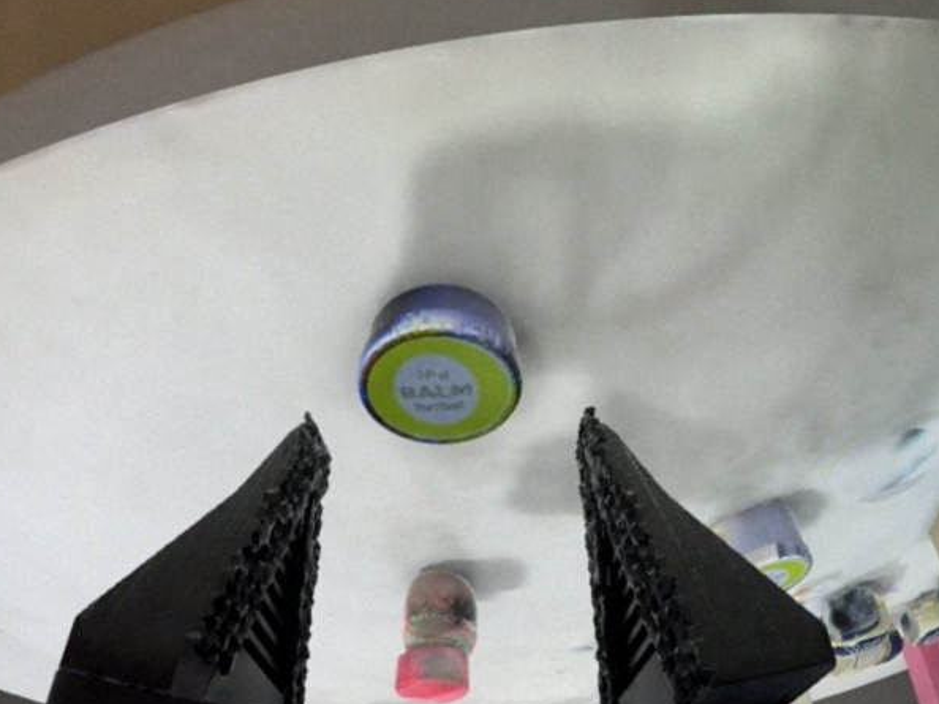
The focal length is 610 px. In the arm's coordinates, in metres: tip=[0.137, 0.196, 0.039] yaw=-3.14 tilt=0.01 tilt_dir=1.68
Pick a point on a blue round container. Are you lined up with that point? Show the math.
Blue round container: at (465, 298)
Going straight down, the gripper lands at: (453, 411)
Offset right in the image ≈ 0.003 m
Offset up in the image ≈ 0.024 m
Image right, in the arm's axes = (cos(yaw), sin(yaw)) = (cos(-3.14), sin(-3.14)) = (-1.000, -0.002)
Image up, in the arm's axes = (-sin(yaw), cos(yaw)) = (0.002, -1.000)
Move = offset right * image right + offset up * image up = 0.003 * (-1.000, -0.002) + 0.024 * (0.002, -1.000) = (-0.003, -0.024) m
Goal = tip + move = (0.137, 0.196) + (-0.003, -0.024) = (0.134, 0.172) m
Distance to move = sqrt((-0.003)^2 + (-0.024)^2) = 0.024 m
Lined up (within 0.02 m)? 0.024 >= 0.02, so no
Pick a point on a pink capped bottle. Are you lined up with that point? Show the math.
Pink capped bottle: at (429, 614)
Going straight down, the gripper lands at: (453, 411)
Offset right in the image ≈ -0.010 m
Offset up in the image ≈ -0.111 m
Image right, in the arm's axes = (cos(yaw), sin(yaw)) = (cos(-3.14), sin(-3.14)) = (-1.000, -0.002)
Image up, in the arm's axes = (-sin(yaw), cos(yaw)) = (0.002, -1.000)
Move = offset right * image right + offset up * image up = -0.010 * (-1.000, -0.002) + (-0.111) * (0.002, -1.000) = (0.010, 0.111) m
Goal = tip + move = (0.137, 0.196) + (0.010, 0.111) = (0.147, 0.307) m
Distance to move = sqrt(0.010^2 + 0.111^2) = 0.111 m
Lined up (within 0.02 m)? 0.111 >= 0.02, so no
